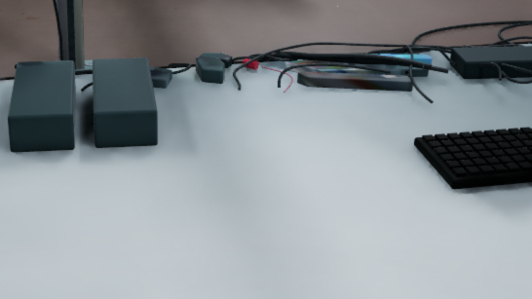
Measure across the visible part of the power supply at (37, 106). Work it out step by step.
True size ≈ 9.0 cm
Edges: (9, 106), (75, 106)
Size in pixels = 75 - 9 = 66 px
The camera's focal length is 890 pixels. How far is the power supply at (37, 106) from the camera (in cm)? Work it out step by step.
Distance = focal length · true size / size in pixels = 890 · 9.0 / 66 = 121.4 cm
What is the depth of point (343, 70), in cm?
149.4
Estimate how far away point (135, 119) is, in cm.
123.8
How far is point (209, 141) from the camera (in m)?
1.277
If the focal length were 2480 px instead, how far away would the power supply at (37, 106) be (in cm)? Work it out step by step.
Distance = focal length · true size / size in pixels = 2480 · 9.0 / 66 = 338.2 cm
